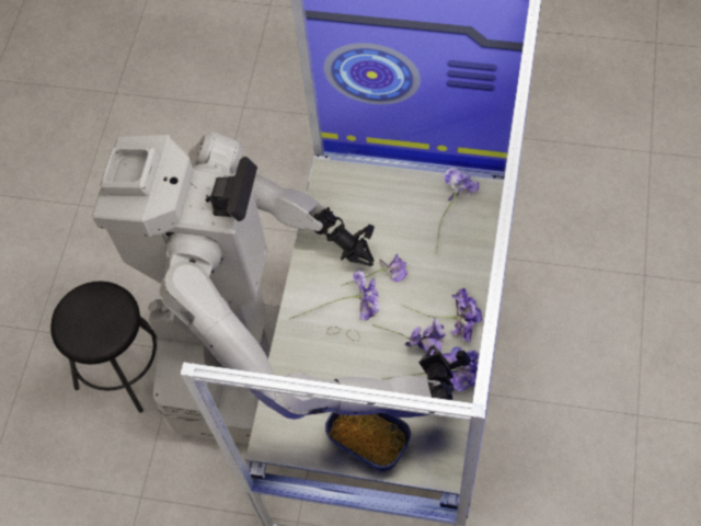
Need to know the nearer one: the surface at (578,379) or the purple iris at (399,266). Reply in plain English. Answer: From the camera's viewpoint, the closer of the surface at (578,379) and the purple iris at (399,266) is the purple iris at (399,266).
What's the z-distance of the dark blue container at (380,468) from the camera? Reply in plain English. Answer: Along the camera's viewing axis, the dark blue container at (380,468) is 3.18 meters out.
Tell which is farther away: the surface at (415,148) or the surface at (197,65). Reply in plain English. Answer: Comparing the surface at (415,148) with the surface at (197,65), the object at greater depth is the surface at (197,65).
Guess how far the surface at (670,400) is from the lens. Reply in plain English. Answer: The distance between the lens and the surface at (670,400) is 4.05 meters.
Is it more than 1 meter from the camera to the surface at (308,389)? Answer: Yes.
